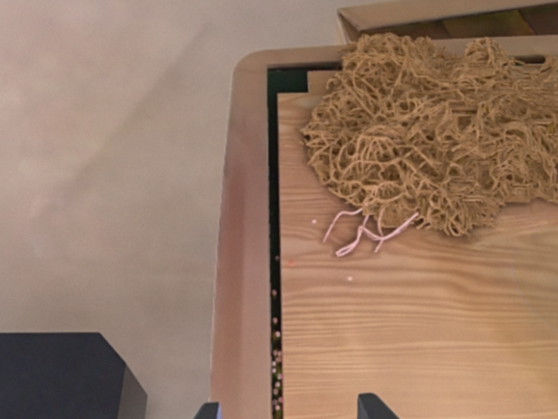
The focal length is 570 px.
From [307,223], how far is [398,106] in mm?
178

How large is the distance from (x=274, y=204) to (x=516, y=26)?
1.15 metres

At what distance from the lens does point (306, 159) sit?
2.278 feet

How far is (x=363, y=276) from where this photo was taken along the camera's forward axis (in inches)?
23.75

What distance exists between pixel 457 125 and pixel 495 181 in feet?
0.25

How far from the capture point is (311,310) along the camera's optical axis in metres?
0.58

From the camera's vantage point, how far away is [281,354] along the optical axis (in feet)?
1.85

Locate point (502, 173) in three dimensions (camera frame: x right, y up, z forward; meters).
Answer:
(0.249, 0.040, 0.641)

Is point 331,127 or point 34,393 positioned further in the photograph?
point 34,393

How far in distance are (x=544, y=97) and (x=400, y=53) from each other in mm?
182

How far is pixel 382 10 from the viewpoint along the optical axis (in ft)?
4.31

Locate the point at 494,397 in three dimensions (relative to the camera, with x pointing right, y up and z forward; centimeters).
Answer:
(19.9, -17.3, 53.1)

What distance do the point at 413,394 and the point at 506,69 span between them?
0.41 m

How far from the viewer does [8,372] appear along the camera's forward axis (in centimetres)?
107.2

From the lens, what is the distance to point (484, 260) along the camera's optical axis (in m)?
0.61

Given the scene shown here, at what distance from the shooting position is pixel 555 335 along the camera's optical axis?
56.4 centimetres

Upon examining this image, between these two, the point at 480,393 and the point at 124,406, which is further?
the point at 124,406

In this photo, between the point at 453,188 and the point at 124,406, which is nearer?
the point at 453,188

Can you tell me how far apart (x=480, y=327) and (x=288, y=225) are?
0.738 ft

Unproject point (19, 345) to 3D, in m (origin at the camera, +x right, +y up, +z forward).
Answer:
(-0.507, -0.265, 1.103)

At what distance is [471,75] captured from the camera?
0.68 metres

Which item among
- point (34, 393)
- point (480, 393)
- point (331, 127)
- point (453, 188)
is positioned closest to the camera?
point (480, 393)

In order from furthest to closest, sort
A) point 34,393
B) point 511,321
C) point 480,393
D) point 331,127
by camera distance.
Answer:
point 34,393, point 331,127, point 511,321, point 480,393
